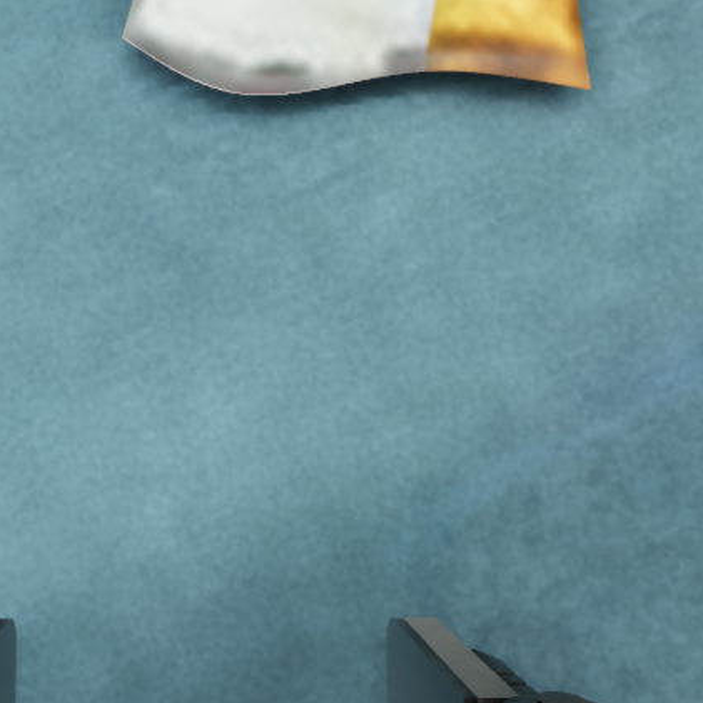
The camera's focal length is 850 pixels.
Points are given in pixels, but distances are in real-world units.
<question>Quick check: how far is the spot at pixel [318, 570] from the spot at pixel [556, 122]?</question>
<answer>11.5 centimetres.</answer>
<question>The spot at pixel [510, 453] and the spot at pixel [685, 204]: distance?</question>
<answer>6.9 centimetres.</answer>
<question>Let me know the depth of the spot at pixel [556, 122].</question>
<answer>20.6 centimetres.</answer>
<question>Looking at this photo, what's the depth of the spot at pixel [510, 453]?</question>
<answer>20.0 centimetres.</answer>
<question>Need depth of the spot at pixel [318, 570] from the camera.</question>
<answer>19.1 centimetres.</answer>
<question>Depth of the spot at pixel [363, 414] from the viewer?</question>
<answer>19.4 centimetres.</answer>
